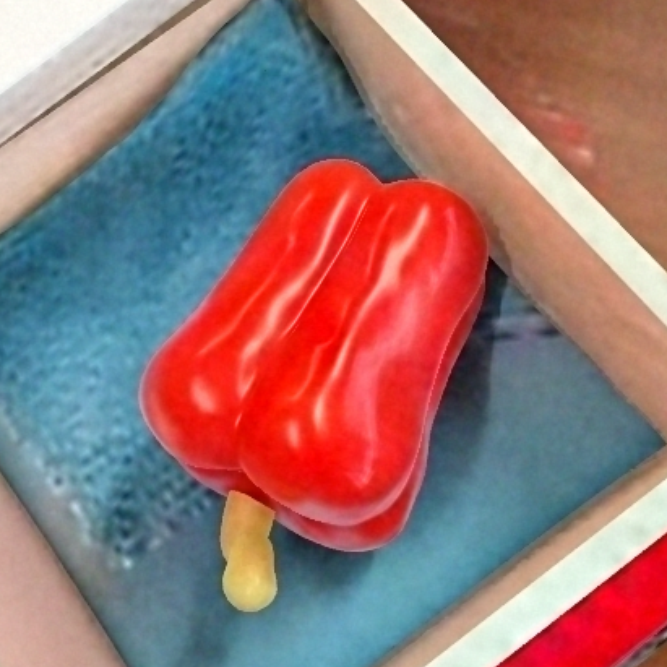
Q: What's the depth of the red pepper near (x=336, y=318) in this frame?
[A] 119 millimeters [B] 248 millimeters [C] 57 millimeters
A: [A] 119 millimeters
Q: From the camera, how far is point (x=323, y=662)?
[A] 238 millimeters [B] 139 millimeters
A: [B] 139 millimeters
Q: Range to point (x=586, y=167)?
[A] 213 millimeters [B] 352 millimeters [C] 129 millimeters
A: [A] 213 millimeters
